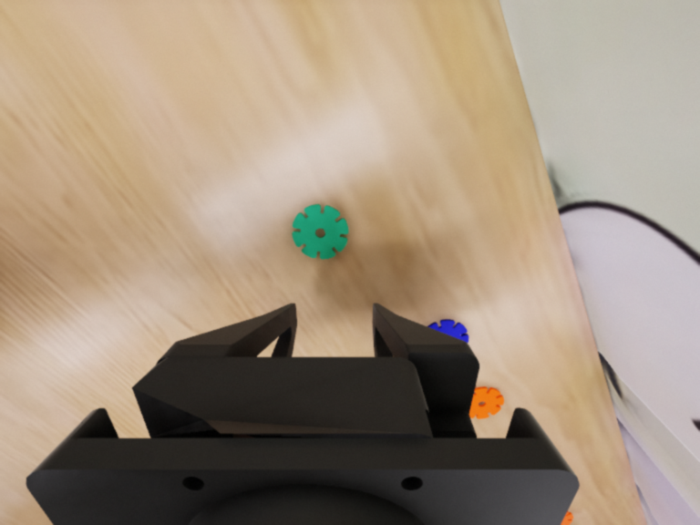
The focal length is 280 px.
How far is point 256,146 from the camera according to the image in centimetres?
14.5

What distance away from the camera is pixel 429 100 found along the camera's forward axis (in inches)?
5.39

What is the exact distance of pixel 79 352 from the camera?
7.81 inches

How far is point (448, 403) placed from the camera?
82mm

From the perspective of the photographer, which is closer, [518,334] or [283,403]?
[283,403]

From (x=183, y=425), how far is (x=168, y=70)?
154 millimetres

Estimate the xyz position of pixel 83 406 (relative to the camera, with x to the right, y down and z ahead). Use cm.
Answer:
(-21.2, 11.4, 21.9)

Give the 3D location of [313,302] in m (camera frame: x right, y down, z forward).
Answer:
(-0.024, 0.026, 0.182)

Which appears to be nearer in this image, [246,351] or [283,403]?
[283,403]

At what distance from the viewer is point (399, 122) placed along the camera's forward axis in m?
0.141

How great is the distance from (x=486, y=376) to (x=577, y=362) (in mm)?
65

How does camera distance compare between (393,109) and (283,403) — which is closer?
(283,403)

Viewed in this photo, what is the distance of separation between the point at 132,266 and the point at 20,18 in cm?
12.3

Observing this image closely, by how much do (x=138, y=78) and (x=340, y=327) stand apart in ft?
0.569

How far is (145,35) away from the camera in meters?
0.127

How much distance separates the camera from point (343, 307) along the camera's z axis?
183 mm

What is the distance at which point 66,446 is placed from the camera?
0.053 metres

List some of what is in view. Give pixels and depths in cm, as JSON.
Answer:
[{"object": "green snowflake block", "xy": [324, 222], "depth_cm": 15.8}, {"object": "orange snowflake block", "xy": [492, 400], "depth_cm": 21.2}]
